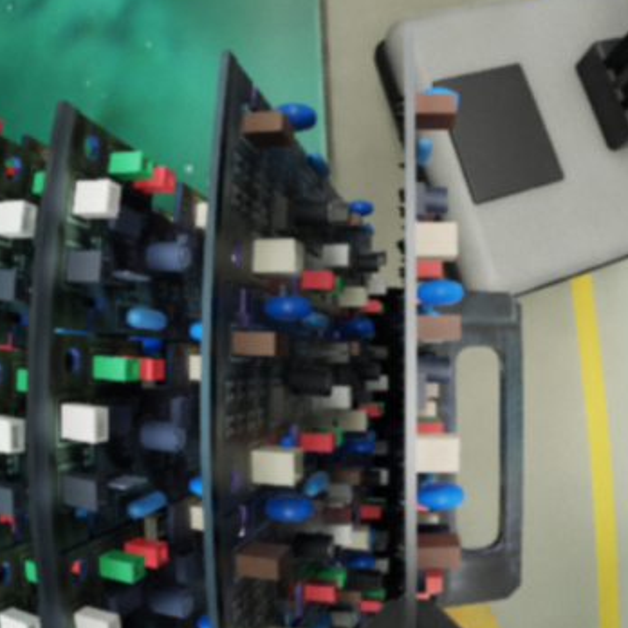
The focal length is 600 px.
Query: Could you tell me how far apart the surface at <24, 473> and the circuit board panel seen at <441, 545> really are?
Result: 8.2 cm
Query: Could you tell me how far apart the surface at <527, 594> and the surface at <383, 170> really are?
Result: 81.1 cm
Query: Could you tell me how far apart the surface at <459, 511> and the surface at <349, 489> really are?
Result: 89.0 cm
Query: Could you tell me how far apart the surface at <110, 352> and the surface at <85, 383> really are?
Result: 1.1 cm
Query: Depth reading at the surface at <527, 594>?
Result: 95.5 cm
